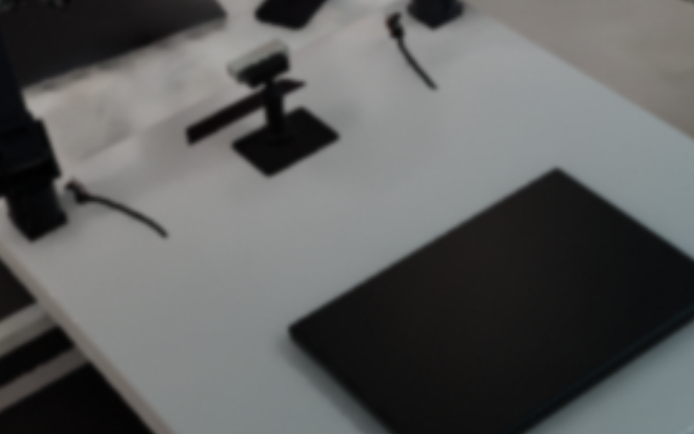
Order the point at (80,419) and the laptop near (401,338) by distance to the camera: which is closest? The laptop near (401,338).
What's the difference between how far the point at (261,118) is and how far the point at (452,409) is from the camera, in cm? No need to be exact. Write numbers in words. Forty-two centimetres.
Could you estimate how far the point at (269,384) is from the camera, in cm? No need to be exact. Write numbers in words. One hundred fifty-seven centimetres.
How far does the camera sit from the point at (371,274), in cm? No need to be exact. Write numbers in words. One hundred sixty-eight centimetres.
Tell me how far into the scene the point at (465,374) sits, measured from the camera. (in cm) No need to be exact. Write numbers in words. One hundred fifty-three centimetres.
